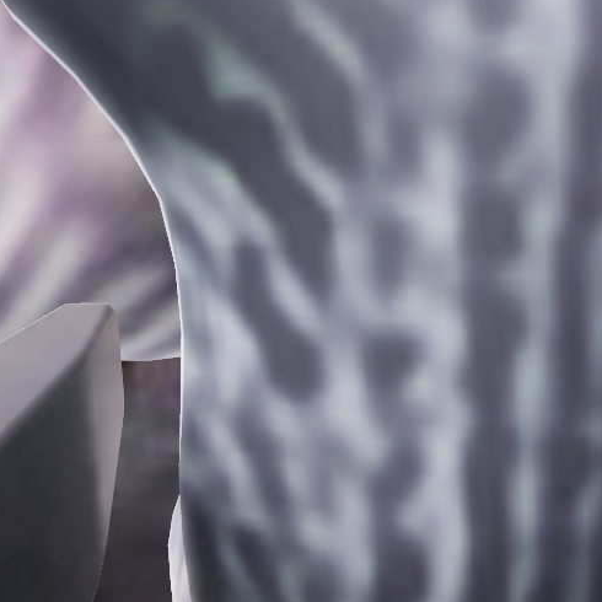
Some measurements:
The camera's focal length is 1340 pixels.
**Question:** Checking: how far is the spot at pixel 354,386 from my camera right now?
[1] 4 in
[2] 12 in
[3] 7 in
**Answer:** [1]

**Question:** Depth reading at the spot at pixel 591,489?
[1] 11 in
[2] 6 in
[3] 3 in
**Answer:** [3]

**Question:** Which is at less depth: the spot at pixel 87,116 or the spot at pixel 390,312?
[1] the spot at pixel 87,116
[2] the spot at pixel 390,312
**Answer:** [2]

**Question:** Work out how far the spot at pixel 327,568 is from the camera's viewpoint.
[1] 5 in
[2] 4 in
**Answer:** [2]

